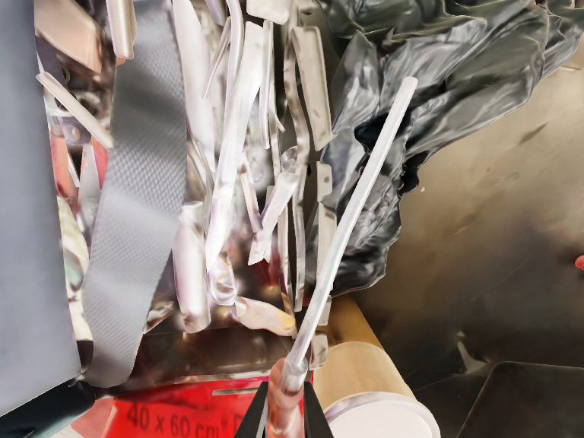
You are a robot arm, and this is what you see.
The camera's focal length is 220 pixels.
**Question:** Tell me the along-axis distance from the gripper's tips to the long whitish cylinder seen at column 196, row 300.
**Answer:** About 7 cm.

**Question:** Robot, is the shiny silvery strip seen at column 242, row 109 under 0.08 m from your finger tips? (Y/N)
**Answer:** N.

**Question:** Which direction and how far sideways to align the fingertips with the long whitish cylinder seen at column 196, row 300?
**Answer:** Left: 8 cm.

